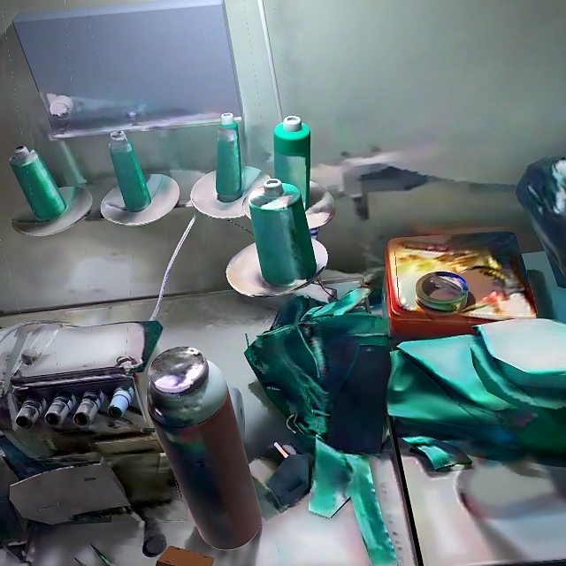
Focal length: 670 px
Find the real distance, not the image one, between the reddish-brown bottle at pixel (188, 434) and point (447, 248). Roughly 572 millimeters.
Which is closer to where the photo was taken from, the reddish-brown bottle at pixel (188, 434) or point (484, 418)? The reddish-brown bottle at pixel (188, 434).
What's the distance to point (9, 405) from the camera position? Roughly 785 millimeters.
